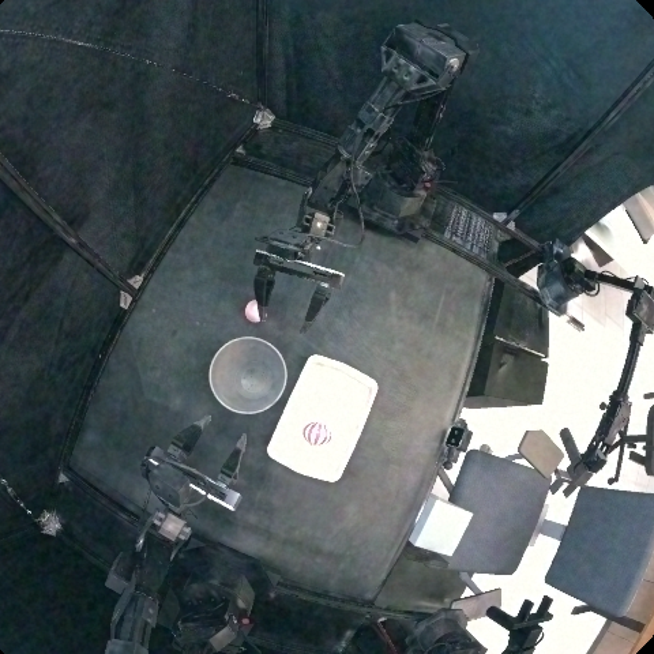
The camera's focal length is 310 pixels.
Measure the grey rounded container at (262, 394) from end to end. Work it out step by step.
Real size ≈ 12.6 cm
Edges: (220, 403), (275, 348)
Apparent size = √((275 - 220)² + (403 - 348)²) = 78 px
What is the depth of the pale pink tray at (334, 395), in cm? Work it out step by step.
Real size ≈ 22.6 cm
Edges: (299, 472), (347, 365)
Apparent size = √((347 - 299)² + (472 - 365)²) = 117 px
Distance = focal length × real size / apparent size = 310 × 22.6 / 117 = 59.9 cm
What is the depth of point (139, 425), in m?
0.533
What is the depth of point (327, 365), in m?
0.599
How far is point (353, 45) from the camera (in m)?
0.478
